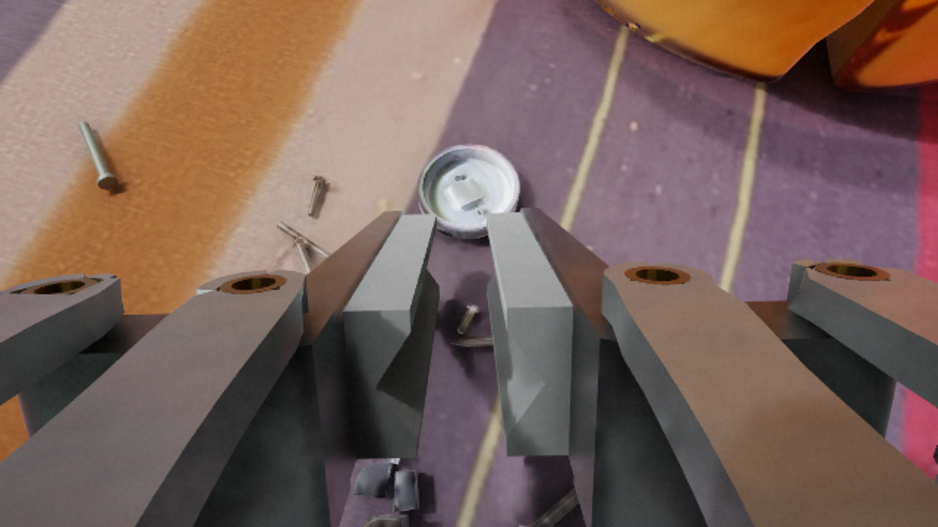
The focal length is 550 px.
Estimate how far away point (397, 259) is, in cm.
8.3
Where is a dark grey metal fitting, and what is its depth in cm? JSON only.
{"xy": [378, 482], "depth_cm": 12.2}
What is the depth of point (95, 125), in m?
0.163
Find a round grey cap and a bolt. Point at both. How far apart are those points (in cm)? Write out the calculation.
Round grey cap: pixel (471, 183), depth ≈ 14.9 cm
Bolt: pixel (103, 182), depth ≈ 15.1 cm
Difference across the image ≈ 10.1 cm
Depth difference = 15.1 - 14.9 = 0.2 cm
Distance = √(difference across the image² + depth difference²) = √(10.1² + 0.2²) = 10.1 cm
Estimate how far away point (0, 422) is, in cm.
13.1
